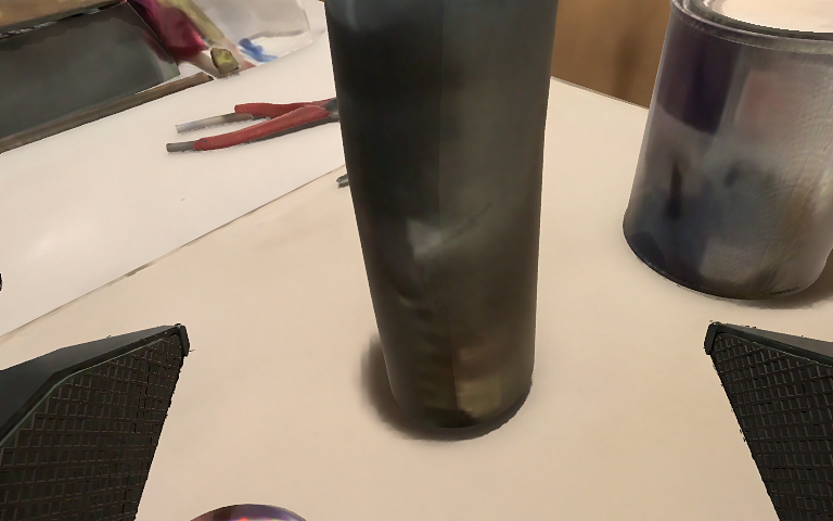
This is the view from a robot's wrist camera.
Give the horizontal offset in the image from the fingertips to the dark grey bottle near (460, 213).
1.0 cm to the right
to reach point (385, 35) the gripper should move how much each direction in its frame
1.2 cm to the left, 4.0 cm up, 8.1 cm forward
What's the along-axis gap between the gripper tips and point (495, 131)?
8.5 cm
Gripper aimed at point (495, 131), within 4 cm?
yes
